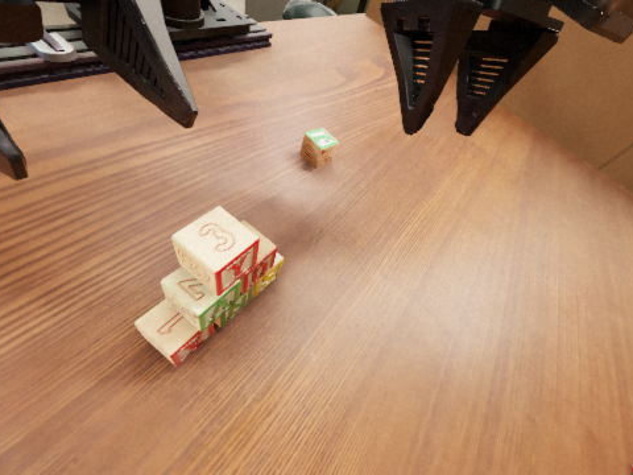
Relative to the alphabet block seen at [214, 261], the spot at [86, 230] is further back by 3.5 in.
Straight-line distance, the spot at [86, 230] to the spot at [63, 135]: 4.3 in.
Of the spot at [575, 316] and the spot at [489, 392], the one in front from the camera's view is the spot at [489, 392].
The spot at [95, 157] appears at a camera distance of 10.7 in.
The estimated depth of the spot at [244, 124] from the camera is 13.8 in.
